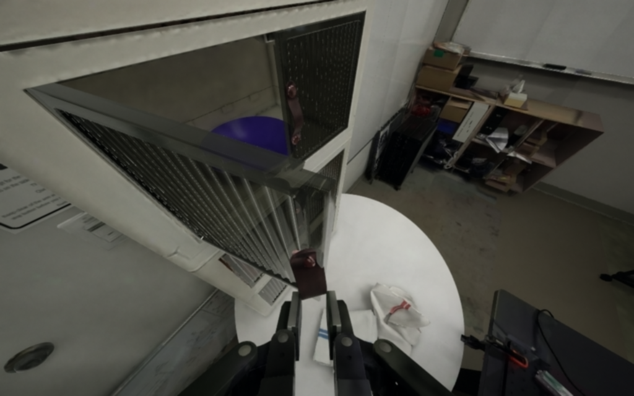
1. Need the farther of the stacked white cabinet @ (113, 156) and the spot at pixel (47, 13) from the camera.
the stacked white cabinet @ (113, 156)
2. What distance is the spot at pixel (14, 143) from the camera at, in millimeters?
109 mm
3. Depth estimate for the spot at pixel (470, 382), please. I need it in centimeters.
66.6 cm
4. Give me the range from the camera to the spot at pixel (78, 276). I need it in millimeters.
432 mm
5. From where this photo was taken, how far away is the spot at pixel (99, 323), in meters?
0.525 m
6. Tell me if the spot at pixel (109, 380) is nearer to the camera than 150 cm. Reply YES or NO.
YES
